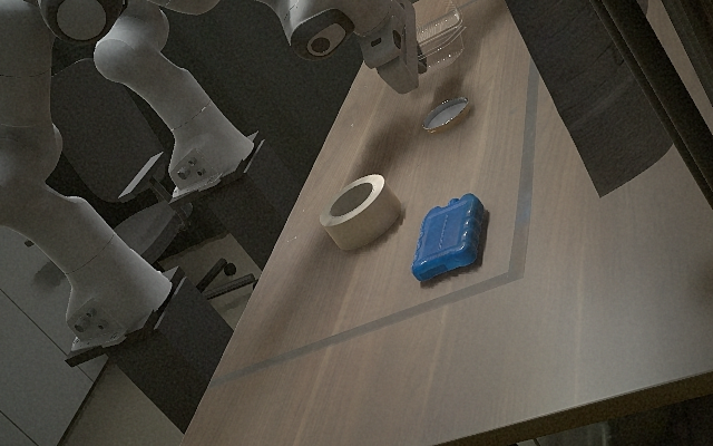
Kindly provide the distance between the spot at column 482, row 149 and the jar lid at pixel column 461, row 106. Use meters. The spot at column 482, row 149 and the jar lid at pixel column 461, row 106 sit about 0.19 m from each other.
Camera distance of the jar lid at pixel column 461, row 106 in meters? As far as I can tell, the jar lid at pixel column 461, row 106 is 1.48 m from the camera.
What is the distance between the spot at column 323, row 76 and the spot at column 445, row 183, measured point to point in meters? The estimated distance from the spot at column 445, row 183 to the spot at column 323, row 76 is 2.41 m.
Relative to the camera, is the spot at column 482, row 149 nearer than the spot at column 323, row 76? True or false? true
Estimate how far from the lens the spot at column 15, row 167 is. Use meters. The spot at column 15, row 167 has a depth from the camera of 1.38 m.
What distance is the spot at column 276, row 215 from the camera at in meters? Measured from the camera, the spot at column 276, row 215 is 1.95 m away.
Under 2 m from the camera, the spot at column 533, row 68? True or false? true
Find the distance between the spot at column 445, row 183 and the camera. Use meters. As far as I can tell, the spot at column 445, row 183 is 1.29 m from the camera.
